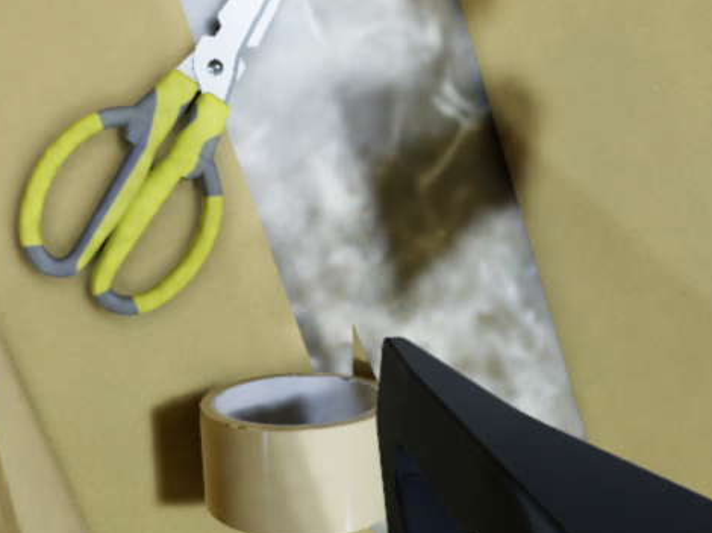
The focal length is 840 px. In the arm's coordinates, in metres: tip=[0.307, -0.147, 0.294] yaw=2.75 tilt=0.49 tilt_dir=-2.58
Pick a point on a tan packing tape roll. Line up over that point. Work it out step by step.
Tan packing tape roll: pixel (308, 482)
Where the gripper would land: (46, 227)
Error right in the picture ≈ 0.098 m
Error up in the picture ≈ -0.101 m
Picture right, in the arm's axes = (cos(yaw), sin(yaw)) = (cos(2.75), sin(2.75)) = (-0.924, 0.382)
Picture up, in the arm's axes = (-sin(yaw), cos(yaw)) = (-0.382, -0.924)
Move = error right × picture right + error up × picture up = 0.098 × (-0.924, 0.382) + (-0.101) × (-0.382, -0.924) = (-0.052, 0.131) m
Goal = tip + move = (0.307, -0.147) + (-0.052, 0.131) = (0.255, -0.016) m
Length of the move = √((-0.052)² + 0.131²) = 0.141 m
Lined up before the move (within 0.02 m)? 0.141 ≥ 0.02, so no
